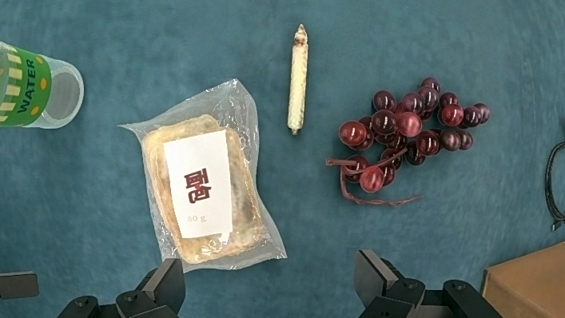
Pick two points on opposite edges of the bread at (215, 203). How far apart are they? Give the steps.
Actual size ≈ 13.6 cm
Edges: (182, 102), (237, 269)
Size in pixels = √((237 − 182)² + (269 − 102)²) = 176 px
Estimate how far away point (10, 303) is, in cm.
29.4
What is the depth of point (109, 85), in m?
0.243
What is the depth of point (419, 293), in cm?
9.1
